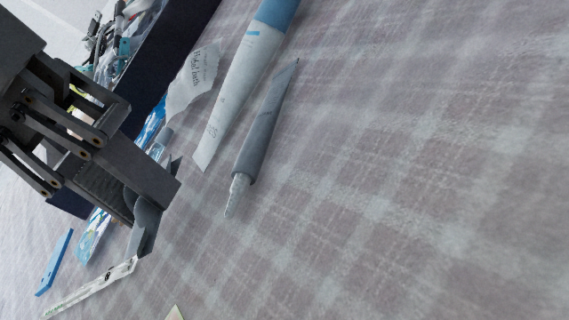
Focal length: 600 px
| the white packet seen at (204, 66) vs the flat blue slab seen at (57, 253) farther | the flat blue slab |
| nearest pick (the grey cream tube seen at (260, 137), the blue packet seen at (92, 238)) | the grey cream tube |
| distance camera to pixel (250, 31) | 44.0 cm |
